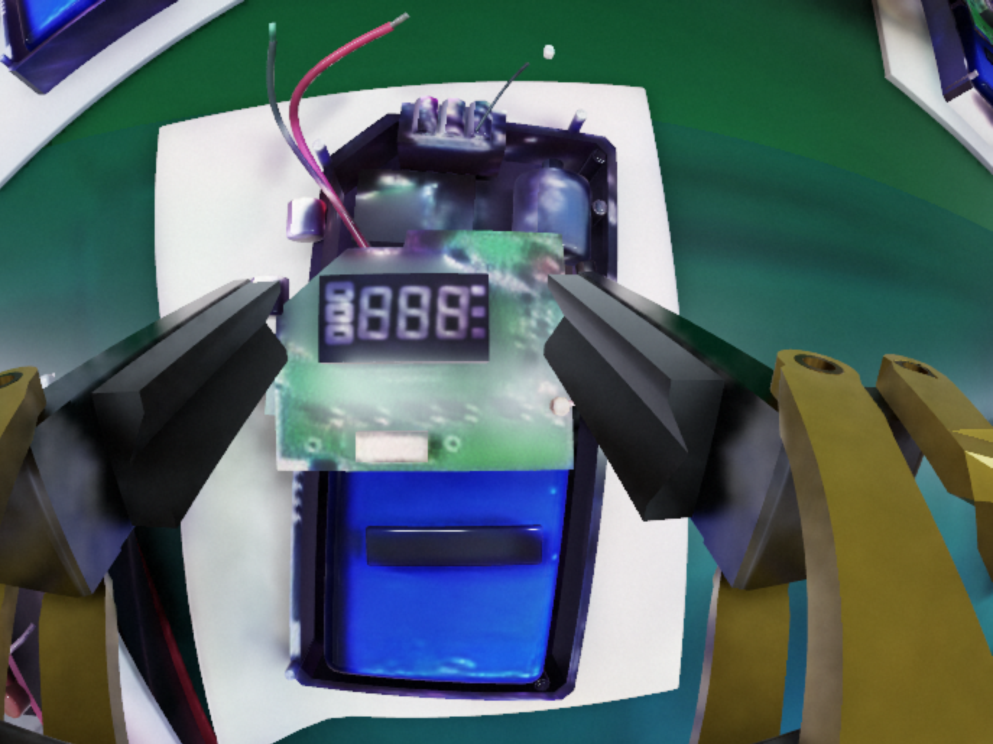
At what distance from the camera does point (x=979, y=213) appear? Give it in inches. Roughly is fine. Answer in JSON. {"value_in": 8}
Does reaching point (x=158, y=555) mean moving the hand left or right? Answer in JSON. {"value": "left"}
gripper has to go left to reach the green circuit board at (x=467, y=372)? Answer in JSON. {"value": false}
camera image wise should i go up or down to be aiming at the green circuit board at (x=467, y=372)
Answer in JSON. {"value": "down"}
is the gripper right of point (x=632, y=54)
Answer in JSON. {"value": false}
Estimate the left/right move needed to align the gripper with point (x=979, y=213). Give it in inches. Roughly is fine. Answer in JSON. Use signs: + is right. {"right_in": 14}
